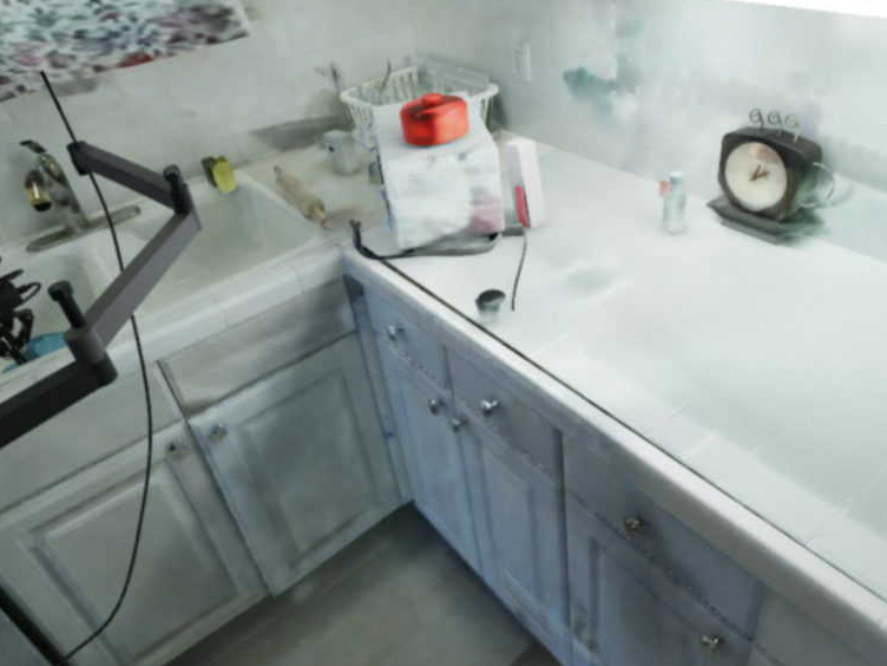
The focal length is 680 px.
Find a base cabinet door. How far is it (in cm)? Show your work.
Location: (284, 456)
Opposite edges: (228, 507), (382, 430)
Size in the image = sqrt((382 - 228)^2 + (507 - 430)^2) = 172 px
Physical size: about 38.6 cm
Distance from the camera = focal length * physical size / size in the image = 680 * 38.6 / 172 = 152.6 cm
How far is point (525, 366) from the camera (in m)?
1.027
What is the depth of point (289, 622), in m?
1.717
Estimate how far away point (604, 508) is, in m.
1.009
